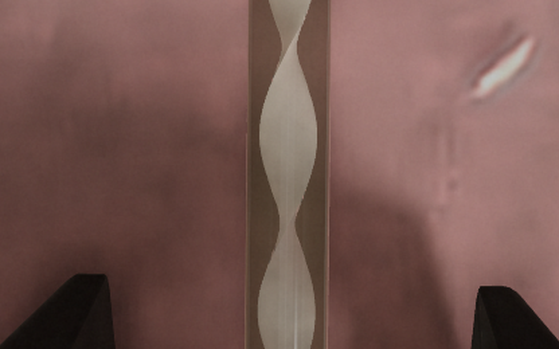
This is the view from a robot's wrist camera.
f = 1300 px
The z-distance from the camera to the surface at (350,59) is 4.9 inches.
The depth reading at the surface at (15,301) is 5.0 inches.
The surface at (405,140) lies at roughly 4.9 inches from the camera.
